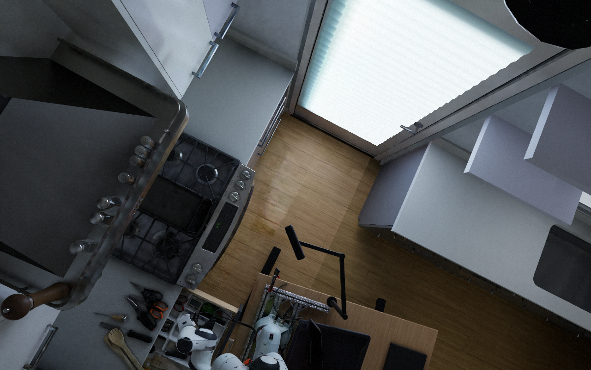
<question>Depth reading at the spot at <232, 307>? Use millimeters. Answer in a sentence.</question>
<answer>The spot at <232, 307> has a depth from the camera of 1939 mm.</answer>
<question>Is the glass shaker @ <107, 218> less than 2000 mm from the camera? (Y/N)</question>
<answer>Y</answer>
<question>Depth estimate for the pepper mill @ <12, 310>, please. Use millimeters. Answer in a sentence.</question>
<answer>The camera is separated from the pepper mill @ <12, 310> by 793 mm.</answer>
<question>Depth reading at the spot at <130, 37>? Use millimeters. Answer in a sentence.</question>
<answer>The camera sees the spot at <130, 37> at a depth of 932 mm.</answer>
